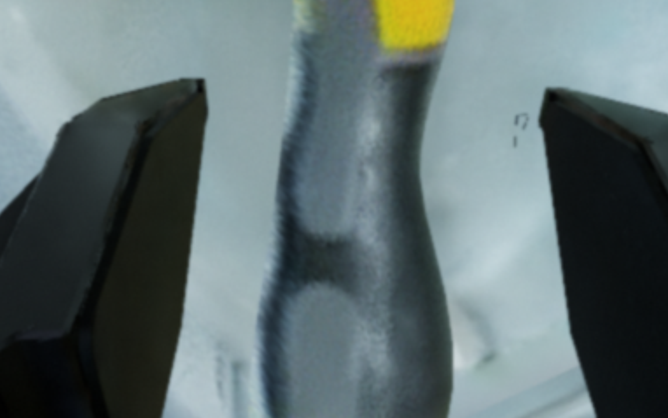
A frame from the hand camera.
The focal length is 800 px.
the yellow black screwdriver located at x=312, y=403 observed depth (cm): 11.3
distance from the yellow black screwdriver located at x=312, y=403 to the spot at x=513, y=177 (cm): 4.6
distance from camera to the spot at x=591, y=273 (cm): 8.5
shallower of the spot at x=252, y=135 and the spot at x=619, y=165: spot at x=619, y=165
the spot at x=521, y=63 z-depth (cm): 11.5
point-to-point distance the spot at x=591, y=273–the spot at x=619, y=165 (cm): 1.4
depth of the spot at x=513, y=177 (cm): 12.2
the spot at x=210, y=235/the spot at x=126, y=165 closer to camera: spot at x=126, y=165
